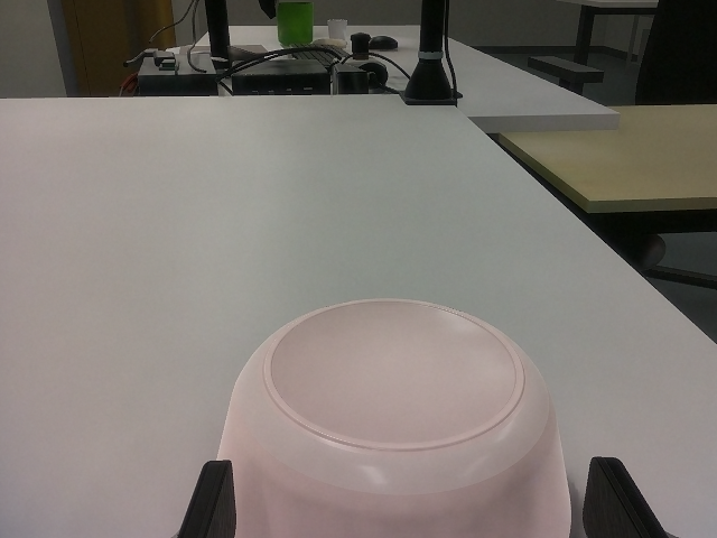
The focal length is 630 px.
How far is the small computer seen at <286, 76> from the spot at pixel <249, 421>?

30.8 in.

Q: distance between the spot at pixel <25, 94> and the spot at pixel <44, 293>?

44.2 in.

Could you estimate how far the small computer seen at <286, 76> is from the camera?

34.9 in.

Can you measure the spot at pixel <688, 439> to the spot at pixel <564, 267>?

5.7 in.

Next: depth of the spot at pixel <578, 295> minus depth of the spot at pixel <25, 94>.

-36.7 in.

